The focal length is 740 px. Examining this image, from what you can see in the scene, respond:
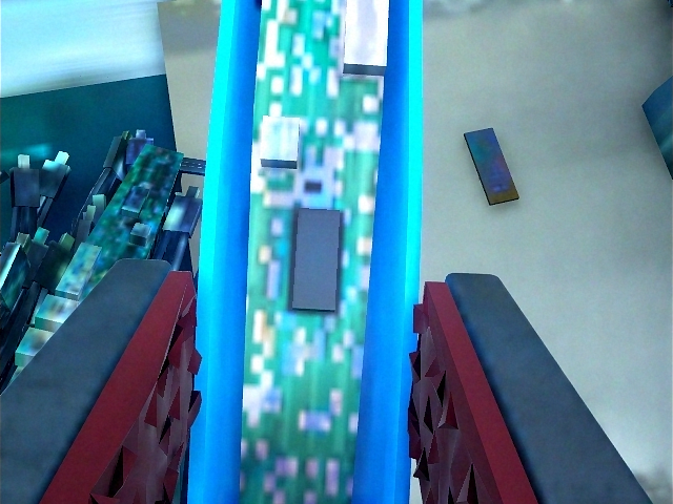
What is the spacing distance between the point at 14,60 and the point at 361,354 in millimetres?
254

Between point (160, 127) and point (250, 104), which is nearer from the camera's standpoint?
point (250, 104)

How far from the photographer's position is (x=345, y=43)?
0.084 m

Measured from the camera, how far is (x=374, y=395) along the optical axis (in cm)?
8.2

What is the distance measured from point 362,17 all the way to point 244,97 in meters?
0.017

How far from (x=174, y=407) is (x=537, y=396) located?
0.098 ft

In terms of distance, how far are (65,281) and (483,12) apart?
0.213m

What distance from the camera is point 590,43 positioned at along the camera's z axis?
0.300 metres

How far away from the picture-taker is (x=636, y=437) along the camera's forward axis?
0.798 feet

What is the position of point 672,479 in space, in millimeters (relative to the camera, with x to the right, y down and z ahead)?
(109, 74, 239)

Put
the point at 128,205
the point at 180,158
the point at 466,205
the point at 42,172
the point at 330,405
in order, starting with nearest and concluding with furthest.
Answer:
1. the point at 330,405
2. the point at 128,205
3. the point at 180,158
4. the point at 42,172
5. the point at 466,205

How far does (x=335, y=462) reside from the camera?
76mm

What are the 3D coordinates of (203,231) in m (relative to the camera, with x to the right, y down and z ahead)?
(-0.014, -0.002, 0.079)

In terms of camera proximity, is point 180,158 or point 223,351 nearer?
point 223,351

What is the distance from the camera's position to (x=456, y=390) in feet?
0.174

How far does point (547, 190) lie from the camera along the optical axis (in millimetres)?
274

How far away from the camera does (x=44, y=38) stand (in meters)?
0.286
